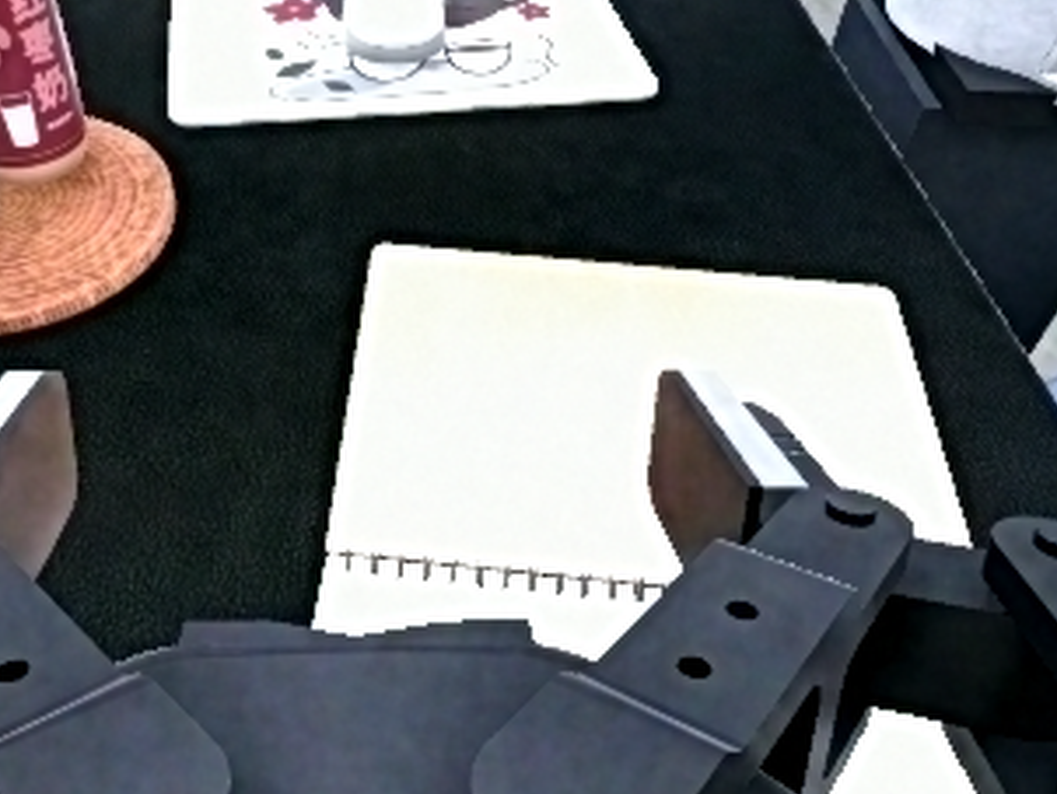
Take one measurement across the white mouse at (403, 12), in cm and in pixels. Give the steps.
Actual size ≈ 5.5 cm
Edge pixels: (343, 12), (444, 12)
Size in the image = 444 - 343 = 101 px
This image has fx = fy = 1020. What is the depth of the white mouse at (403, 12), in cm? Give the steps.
Distance = focal length × actual size / size in the image = 1020 × 5.5 / 101 = 55.5 cm
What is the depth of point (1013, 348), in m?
0.42
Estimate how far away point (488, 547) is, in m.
0.34
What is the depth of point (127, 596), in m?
0.33
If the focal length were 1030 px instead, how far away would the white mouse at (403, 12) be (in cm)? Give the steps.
Distance = focal length × actual size / size in the image = 1030 × 5.5 / 101 = 56.1 cm
